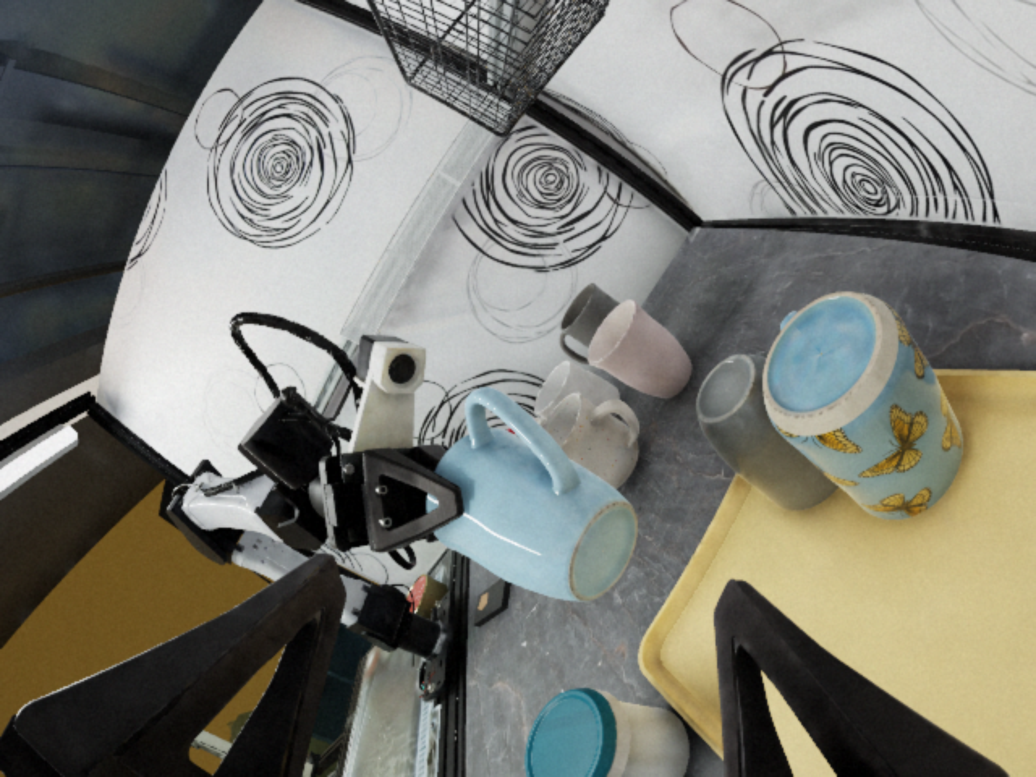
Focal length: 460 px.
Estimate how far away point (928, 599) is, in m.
0.151
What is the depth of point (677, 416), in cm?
48.0
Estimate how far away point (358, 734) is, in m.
0.742
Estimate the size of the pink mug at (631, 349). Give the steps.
True span ≈ 12.2 cm
Edge pixels: (602, 323), (679, 392)
Apparent span = √((679 - 602)² + (392 - 323)²) = 103 px
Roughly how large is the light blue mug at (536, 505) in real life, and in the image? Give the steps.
True span ≈ 12.2 cm
Edge pixels: (446, 453), (629, 558)
Apparent span = √((629 - 446)² + (558 - 453)²) = 211 px
